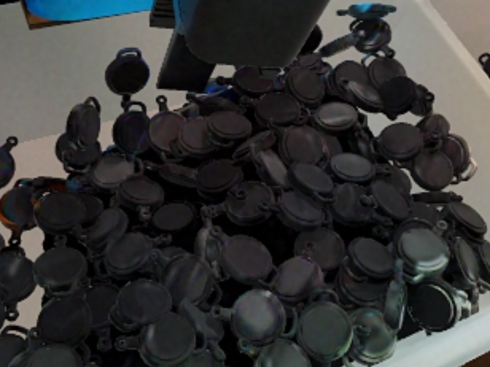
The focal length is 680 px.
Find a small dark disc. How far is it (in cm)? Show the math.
Location: (46, 181)
Edge pixels: (22, 181), (96, 188)
Size in the image = sqrt((96 - 22)**2 + (188 - 181)**2) = 74 px
Real size ~ 4.0 cm
Distance from the camera = focal length * real size / size in the image = 680 * 4.0 / 74 = 36.8 cm
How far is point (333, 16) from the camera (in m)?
0.467
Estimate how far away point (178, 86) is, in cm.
32.7
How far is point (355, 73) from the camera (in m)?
0.428
